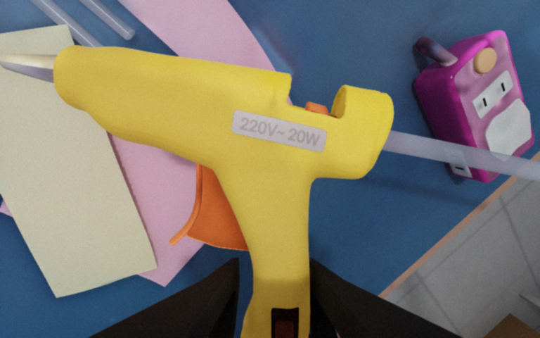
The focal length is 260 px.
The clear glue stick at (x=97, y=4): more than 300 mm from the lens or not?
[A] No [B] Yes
A
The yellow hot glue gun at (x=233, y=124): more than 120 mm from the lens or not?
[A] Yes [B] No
B
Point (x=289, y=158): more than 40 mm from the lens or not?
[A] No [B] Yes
B
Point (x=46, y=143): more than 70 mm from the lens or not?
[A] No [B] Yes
B
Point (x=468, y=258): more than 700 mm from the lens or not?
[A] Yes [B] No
A
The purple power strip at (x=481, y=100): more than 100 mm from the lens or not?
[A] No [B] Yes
B
